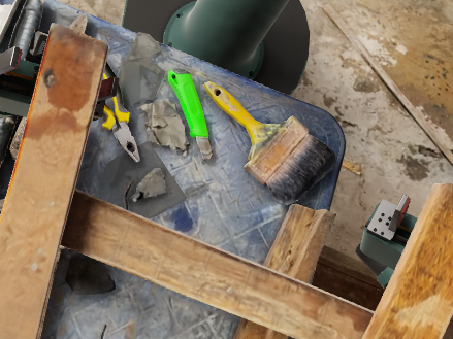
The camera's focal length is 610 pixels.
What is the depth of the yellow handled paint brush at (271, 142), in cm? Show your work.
Real size ≈ 22.3 cm
Endpoints: (214, 83), (313, 185)
Size in pixels = √((313 − 214)² + (185 − 83)²) = 142 px
Depth = focal length × real size ÷ size in pixels = 610 × 22.3 ÷ 142 = 95.8 cm
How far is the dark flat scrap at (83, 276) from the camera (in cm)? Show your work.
Real size ≈ 6.7 cm
Endpoints: (66, 276), (114, 276)
Size in pixels = 114 − 66 = 48 px
Depth = focal length × real size ÷ size in pixels = 610 × 6.7 ÷ 48 = 85.1 cm
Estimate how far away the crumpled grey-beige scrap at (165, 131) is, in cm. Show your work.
Real size ≈ 8.1 cm
Endpoints: (156, 100), (171, 149)
Size in pixels = √((171 − 156)² + (149 − 100)²) = 51 px
Depth = focal length × real size ÷ size in pixels = 610 × 8.1 ÷ 51 = 96.9 cm
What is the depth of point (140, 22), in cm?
147.2
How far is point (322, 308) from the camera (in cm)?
55.2
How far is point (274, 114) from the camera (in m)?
1.005
